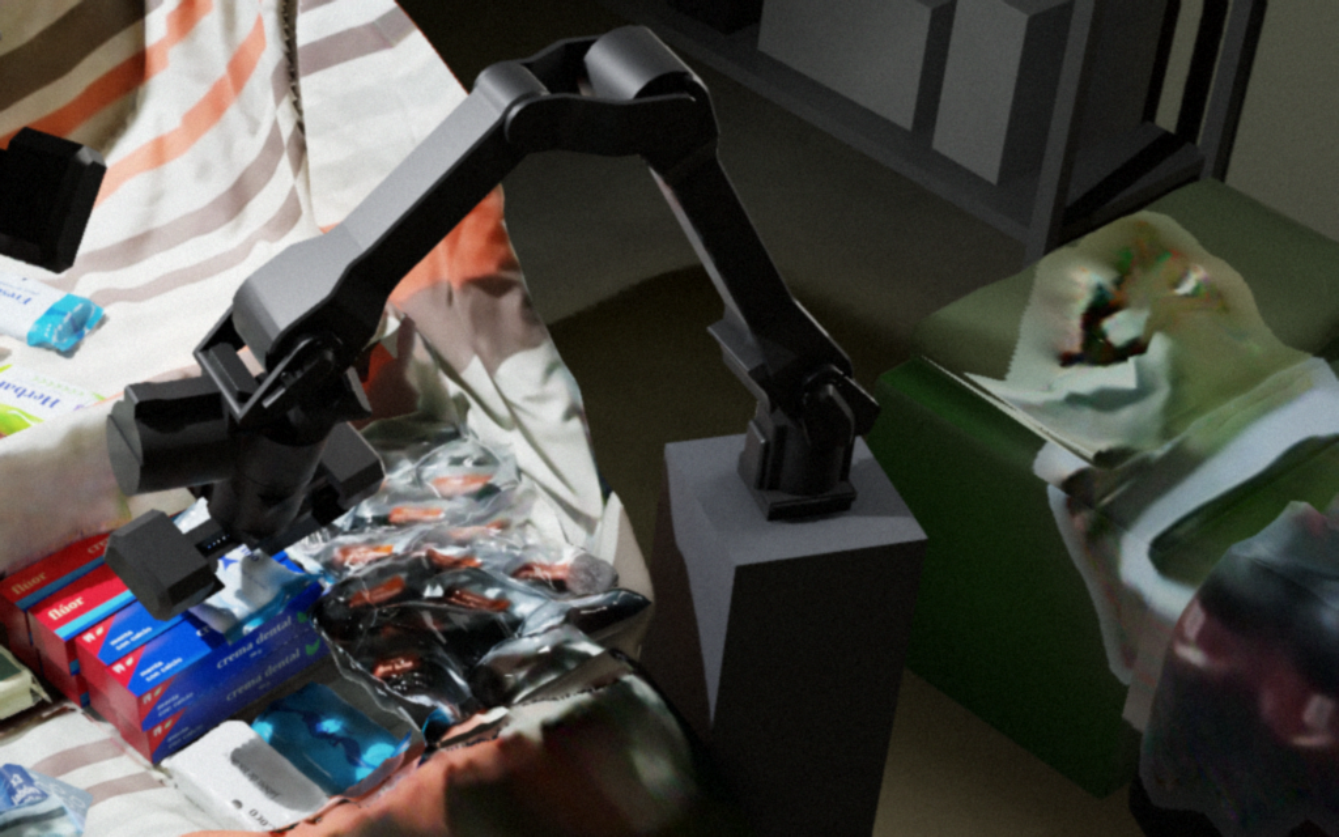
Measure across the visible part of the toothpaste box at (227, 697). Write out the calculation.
Physical span ≈ 15.0 cm
Edges: (127, 741), (326, 655)
Apparent span = √((326 - 127)² + (741 - 655)²) = 217 px
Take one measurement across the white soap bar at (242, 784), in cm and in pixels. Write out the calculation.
Physical span ≈ 5.8 cm
Edges: (213, 818), (273, 749)
Apparent span = √((273 - 213)² + (818 - 749)²) = 91 px
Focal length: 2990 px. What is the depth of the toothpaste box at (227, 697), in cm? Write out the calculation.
Distance from the camera = focal length · physical span / apparent span = 2990 · 15.0 / 217 = 206.7 cm
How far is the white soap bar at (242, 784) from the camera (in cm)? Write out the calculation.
Distance from the camera = focal length · physical span / apparent span = 2990 · 5.8 / 91 = 190.6 cm
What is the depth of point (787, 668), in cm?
205.0
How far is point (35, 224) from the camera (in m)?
1.410
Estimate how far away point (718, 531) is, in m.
2.006
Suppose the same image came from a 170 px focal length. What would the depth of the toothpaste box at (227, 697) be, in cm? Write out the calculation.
Distance from the camera = focal length · physical span / apparent span = 170 · 15.0 / 217 = 11.8 cm
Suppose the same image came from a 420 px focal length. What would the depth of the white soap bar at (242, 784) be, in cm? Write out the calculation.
Distance from the camera = focal length · physical span / apparent span = 420 · 5.8 / 91 = 26.8 cm
